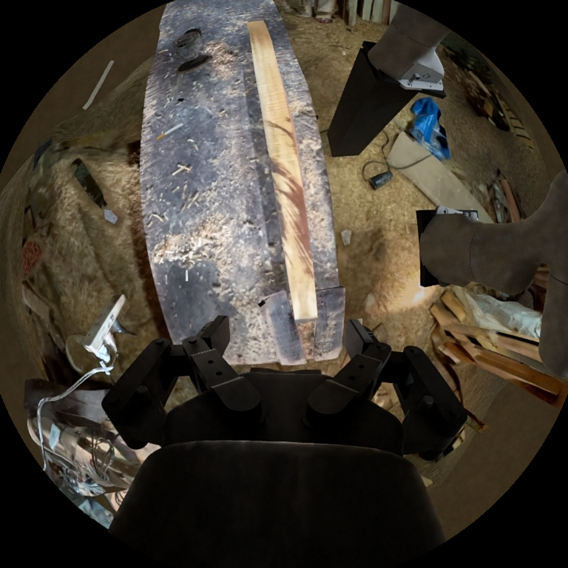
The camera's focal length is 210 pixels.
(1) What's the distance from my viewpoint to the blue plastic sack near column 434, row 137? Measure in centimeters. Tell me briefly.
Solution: It's roughly 73.5 cm from the lens.
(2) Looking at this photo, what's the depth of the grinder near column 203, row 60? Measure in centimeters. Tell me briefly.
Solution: 27.2 cm, roughly.
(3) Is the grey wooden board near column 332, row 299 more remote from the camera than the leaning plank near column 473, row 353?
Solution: No.
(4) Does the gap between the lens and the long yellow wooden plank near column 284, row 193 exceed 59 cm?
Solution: No.
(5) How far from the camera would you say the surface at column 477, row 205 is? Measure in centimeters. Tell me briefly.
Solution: Looks like 81.2 cm.
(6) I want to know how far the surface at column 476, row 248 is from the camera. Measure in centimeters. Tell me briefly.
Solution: Depth: 22.7 cm.
